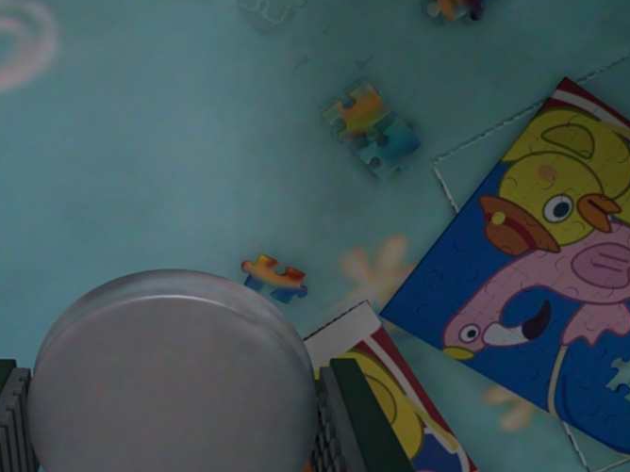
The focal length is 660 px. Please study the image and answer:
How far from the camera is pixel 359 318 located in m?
0.250

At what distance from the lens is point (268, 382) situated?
11.6 centimetres

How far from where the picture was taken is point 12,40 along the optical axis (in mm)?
197

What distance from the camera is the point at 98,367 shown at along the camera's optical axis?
0.360 feet

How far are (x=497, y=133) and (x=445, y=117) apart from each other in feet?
0.062

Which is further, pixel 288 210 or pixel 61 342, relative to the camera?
pixel 288 210

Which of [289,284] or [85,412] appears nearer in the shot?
[85,412]

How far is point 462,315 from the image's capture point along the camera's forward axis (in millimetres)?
256

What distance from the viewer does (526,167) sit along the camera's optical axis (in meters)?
0.238

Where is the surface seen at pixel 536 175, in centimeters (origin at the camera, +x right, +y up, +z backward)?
(7.3, 2.1, -24.0)

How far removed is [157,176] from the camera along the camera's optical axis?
221mm

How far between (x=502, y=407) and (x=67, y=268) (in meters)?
0.175

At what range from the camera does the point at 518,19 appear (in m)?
0.222

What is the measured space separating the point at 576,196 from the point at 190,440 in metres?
0.176

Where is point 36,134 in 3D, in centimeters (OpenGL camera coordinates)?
(-9.3, 3.4, -20.9)

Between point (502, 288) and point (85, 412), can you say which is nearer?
point (85, 412)

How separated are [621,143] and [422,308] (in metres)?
0.085
